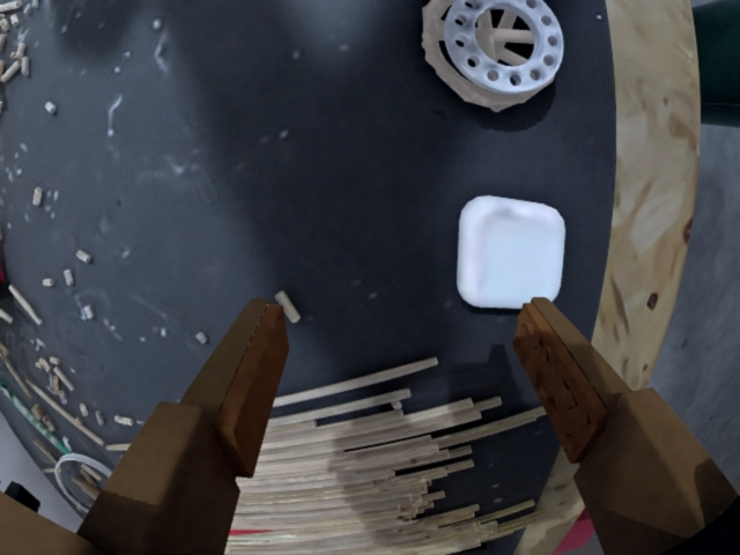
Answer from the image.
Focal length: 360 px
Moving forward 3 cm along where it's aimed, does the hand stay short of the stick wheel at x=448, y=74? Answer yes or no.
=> Yes.
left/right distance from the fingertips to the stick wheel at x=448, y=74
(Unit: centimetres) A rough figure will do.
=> Right 2 cm.
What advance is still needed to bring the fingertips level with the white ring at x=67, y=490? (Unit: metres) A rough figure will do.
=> About 0.05 m.
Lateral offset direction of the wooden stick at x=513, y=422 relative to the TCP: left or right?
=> Right.
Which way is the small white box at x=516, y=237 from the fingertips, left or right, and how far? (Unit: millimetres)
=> Right 48 mm.
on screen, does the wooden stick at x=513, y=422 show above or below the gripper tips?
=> Below.
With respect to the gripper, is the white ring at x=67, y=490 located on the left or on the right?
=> Left.
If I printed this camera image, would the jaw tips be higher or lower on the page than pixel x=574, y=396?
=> Higher.
